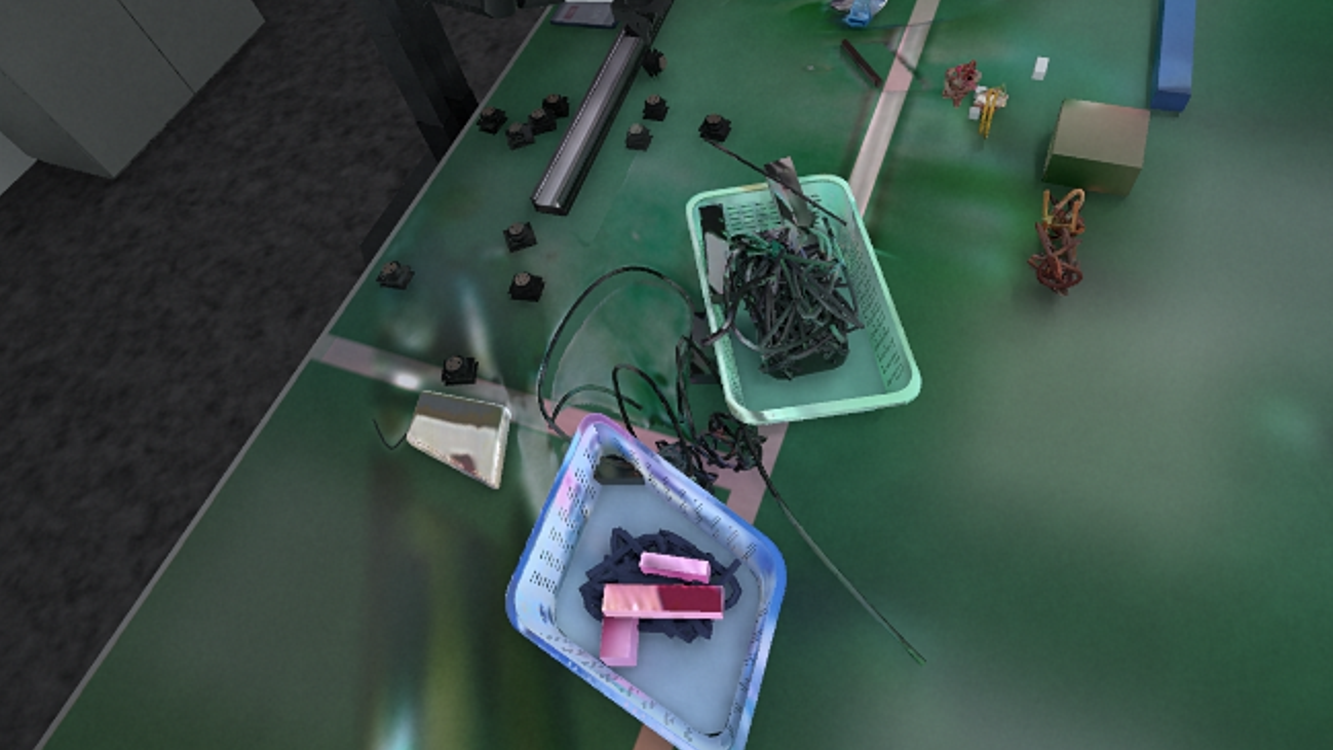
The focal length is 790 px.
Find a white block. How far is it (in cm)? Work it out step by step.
Position in the image: (444, 428)
Opposite edges: (452, 466), (465, 399)
Size in pixels = √((465 − 452)² + (466 − 399)²) = 68 px
Actual size ≈ 11.2 cm
Distance from the camera = focal length × actual size / size in pixels = 790 × 11.2 / 68 = 130.1 cm
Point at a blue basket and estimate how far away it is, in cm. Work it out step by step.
Position in the image: (691, 681)
Opposite edges: (542, 509), (763, 671)
Size in pixels = √((763 − 542)² + (671 − 509)²) = 274 px
Actual size ≈ 36.0 cm
Distance from the camera = focal length × actual size / size in pixels = 790 × 36.0 / 274 = 103.8 cm
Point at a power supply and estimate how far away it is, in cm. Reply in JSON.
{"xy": [1091, 161], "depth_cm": 130.6}
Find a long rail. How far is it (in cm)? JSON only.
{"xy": [590, 111], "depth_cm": 158.5}
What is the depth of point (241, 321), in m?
2.457
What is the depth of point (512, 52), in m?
3.000
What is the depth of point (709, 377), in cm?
123.1
